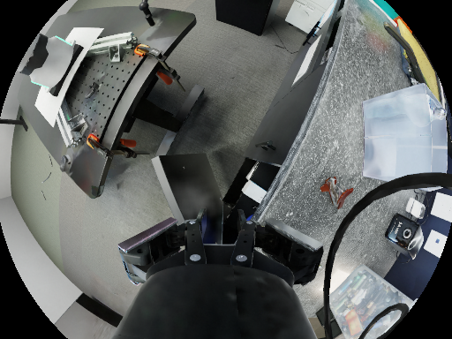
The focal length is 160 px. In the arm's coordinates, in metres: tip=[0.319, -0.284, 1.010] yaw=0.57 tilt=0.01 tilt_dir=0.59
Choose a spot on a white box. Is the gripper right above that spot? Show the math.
White box: at (249, 188)
Spot straight below the gripper: (224, 163)
Offset right in the image: about 0.092 m
Offset up in the image: about -0.057 m
Image right, in the arm's axes = (cos(yaw), sin(yaw)) = (cos(0.57), sin(0.57)) = (0.842, 0.540)
Image up, in the arm's axes = (-sin(yaw), cos(yaw)) = (-0.540, 0.842)
Move = offset right * image right + offset up * image up = 0.092 * (0.842, 0.540) + (-0.057) * (-0.540, 0.842) = (0.108, 0.002) m
Target = tip + move = (0.319, -0.284) + (0.108, 0.002) = (0.427, -0.282) m
Length of the move = sqrt(0.108^2 + 0.002^2) = 0.108 m
Lined up (within 0.02 m)? 0.108 >= 0.02, so no
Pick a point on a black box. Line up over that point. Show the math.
Black box: at (394, 232)
Spot straight below the gripper: (224, 163)
Offset right in the image: about 0.431 m
Offset up in the image: about -0.109 m
Image right, in the arm's axes = (cos(yaw), sin(yaw)) = (cos(0.57), sin(0.57)) = (0.842, 0.540)
Image up, in the arm's axes = (-sin(yaw), cos(yaw)) = (-0.540, 0.842)
Move = offset right * image right + offset up * image up = 0.431 * (0.842, 0.540) + (-0.109) * (-0.540, 0.842) = (0.422, 0.141) m
Target = tip + move = (0.319, -0.284) + (0.422, 0.141) = (0.741, -0.143) m
Length of the move = sqrt(0.422^2 + 0.141^2) = 0.445 m
Lined up already (within 0.02 m)? 0.445 >= 0.02, so no
